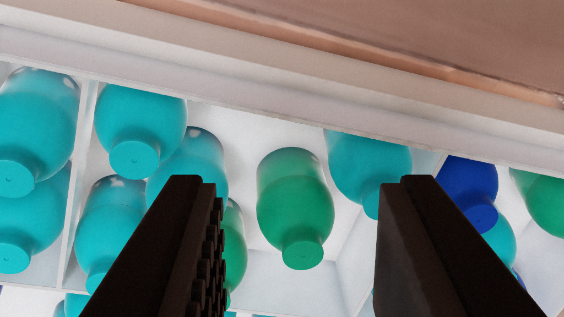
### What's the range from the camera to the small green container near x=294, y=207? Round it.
about 18cm

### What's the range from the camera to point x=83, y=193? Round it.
about 21cm

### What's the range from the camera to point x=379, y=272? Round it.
about 8cm

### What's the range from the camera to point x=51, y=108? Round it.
about 16cm

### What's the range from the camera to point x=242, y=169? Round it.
about 21cm

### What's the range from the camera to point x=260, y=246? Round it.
about 23cm

